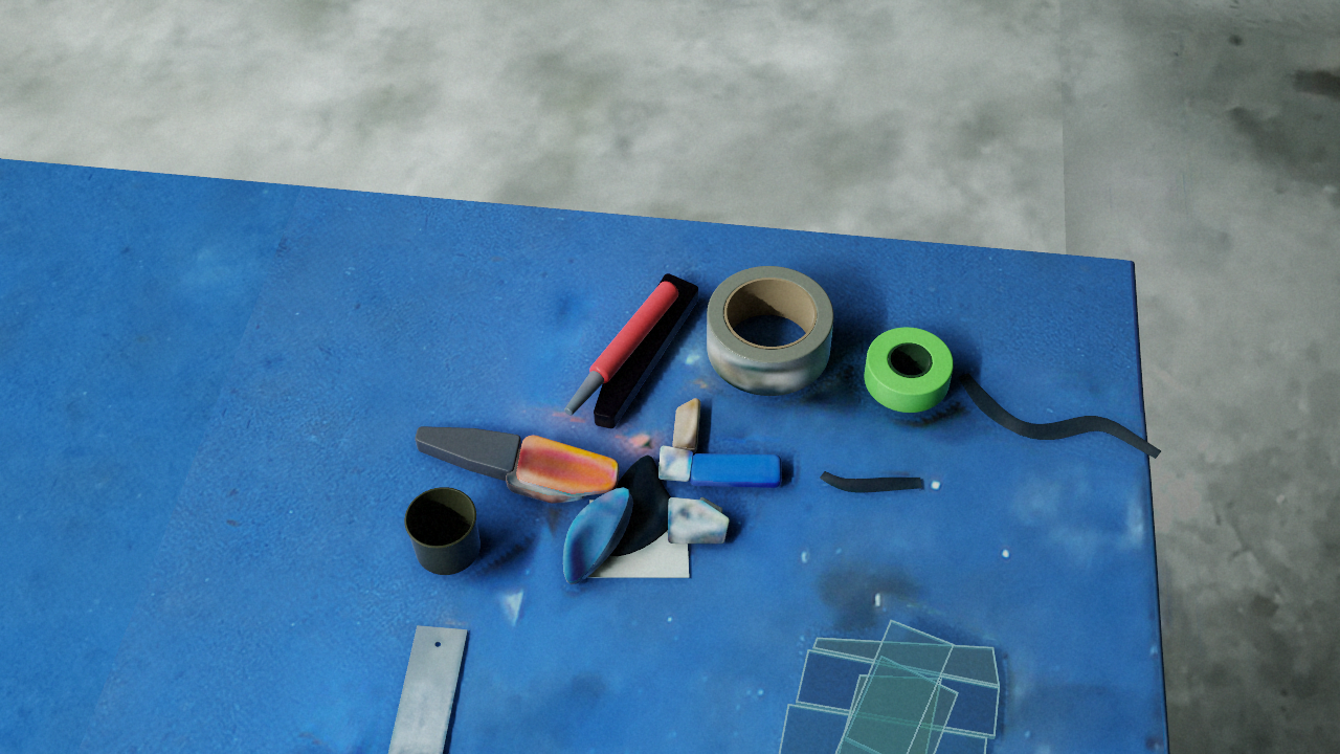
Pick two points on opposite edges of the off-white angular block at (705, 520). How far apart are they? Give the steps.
Actual span ≈ 4.7 cm
Opposite edges: (667, 520), (729, 520)
Span in pixels = 729 - 667 = 62 px
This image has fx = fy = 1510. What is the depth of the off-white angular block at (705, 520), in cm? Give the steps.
Depth = focal length · actual span / span in pixels = 1510 · 4.7 / 62 = 114.5 cm
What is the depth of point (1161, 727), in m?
1.069
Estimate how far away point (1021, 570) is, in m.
1.148
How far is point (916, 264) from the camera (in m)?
1.338
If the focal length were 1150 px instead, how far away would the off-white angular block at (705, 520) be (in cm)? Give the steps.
Depth = focal length · actual span / span in pixels = 1150 · 4.7 / 62 = 87.2 cm
